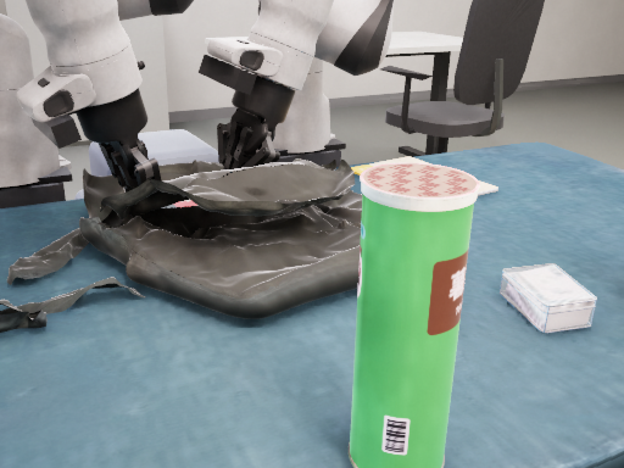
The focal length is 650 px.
How far away from the viewer does the green chip can at (417, 377) sit?
1. 21.5 centimeters 2. 136.1 centimeters 3. 39.8 centimeters 4. 73.6 centimeters
3.
How far away from the viewer does the spot at pixel (109, 23) sit?
1. 145.0 centimeters 2. 673.7 centimeters 3. 312.6 centimeters 4. 67.3 centimeters
4.
How far away from the viewer does the dark backpack at (272, 267) sit?
1. 68.2 centimeters 2. 44.1 centimeters 3. 105.5 centimeters 4. 28.5 centimeters
1.
How far away from the viewer does the spot at pixel (306, 46) sit?
1. 82.0 centimeters 2. 40.4 centimeters
1.
How far away from the viewer does the spot at pixel (251, 317) sit?
1. 13.6 centimeters 2. 61.6 centimeters 3. 130.9 centimeters 4. 29.0 centimeters
2.
How far away from the viewer does the spot at pixel (307, 131) sit?
1. 119.1 centimeters 2. 366.9 centimeters 3. 209.0 centimeters
1.
Depth to the spot at pixel (288, 213), please.
1. 155.1 centimeters 2. 82.5 centimeters 3. 548.4 centimeters 4. 291.7 centimeters
2.
From where this photo was taken, how far away is the spot at pixel (410, 285)?
1. 9.5 centimeters 2. 37.5 centimeters 3. 74.6 centimeters 4. 18.9 centimeters
2.
